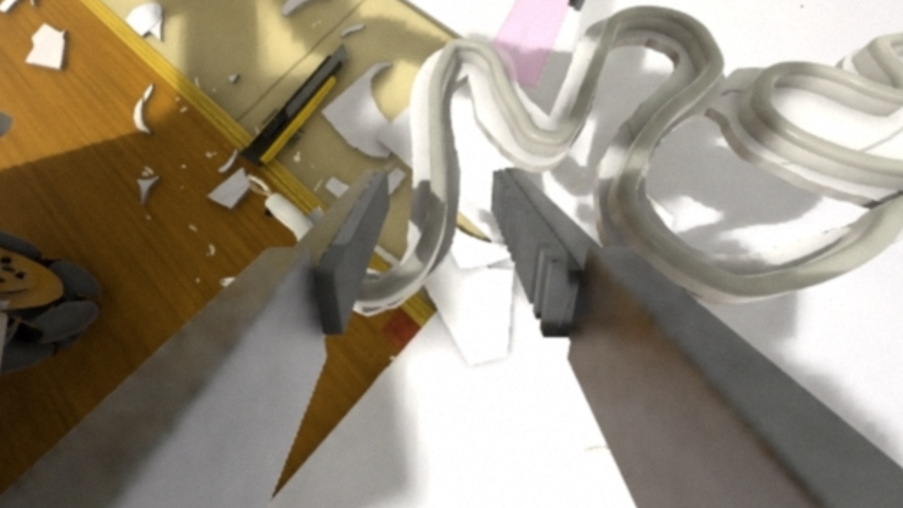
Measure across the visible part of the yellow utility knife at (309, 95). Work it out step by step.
True size ≈ 16.6 cm
Endpoints: (250, 161), (348, 53)
Size in the image = √((348 - 250)² + (161 - 53)²) = 146 px
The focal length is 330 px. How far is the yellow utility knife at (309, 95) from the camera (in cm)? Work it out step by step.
Depth = focal length · true size / size in the image = 330 · 16.6 / 146 = 37.5 cm
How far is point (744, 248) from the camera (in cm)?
27.8
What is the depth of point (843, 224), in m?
0.274
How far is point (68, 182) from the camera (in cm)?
39.1
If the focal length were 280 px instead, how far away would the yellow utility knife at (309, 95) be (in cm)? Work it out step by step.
Depth = focal length · true size / size in the image = 280 · 16.6 / 146 = 31.8 cm
